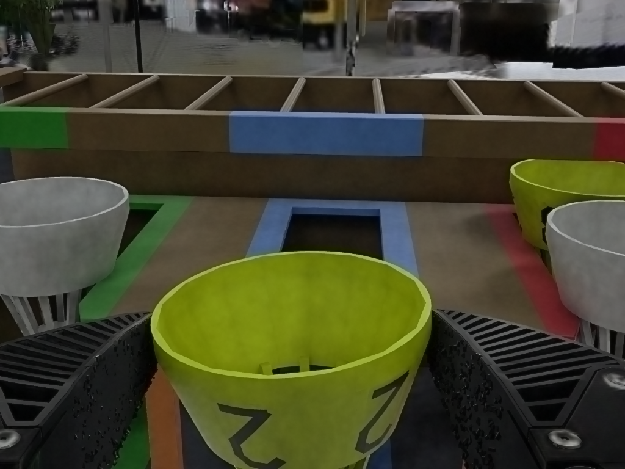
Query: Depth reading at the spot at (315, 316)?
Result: 8.0 inches
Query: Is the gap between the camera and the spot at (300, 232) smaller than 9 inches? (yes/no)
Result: no
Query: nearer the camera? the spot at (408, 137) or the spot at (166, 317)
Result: the spot at (166, 317)
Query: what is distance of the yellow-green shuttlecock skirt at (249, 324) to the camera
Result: 7.9 inches
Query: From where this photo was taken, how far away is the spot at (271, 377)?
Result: 5.6 inches
